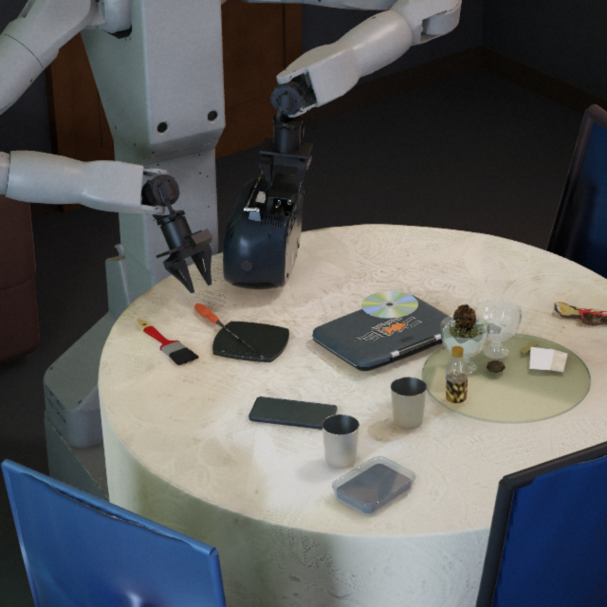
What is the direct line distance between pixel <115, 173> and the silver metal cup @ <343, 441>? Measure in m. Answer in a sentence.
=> My estimate is 0.82 m.
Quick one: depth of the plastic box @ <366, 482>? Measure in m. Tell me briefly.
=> About 3.60 m.
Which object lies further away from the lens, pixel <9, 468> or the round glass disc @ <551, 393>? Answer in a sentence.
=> The round glass disc @ <551, 393>, it's more distant.
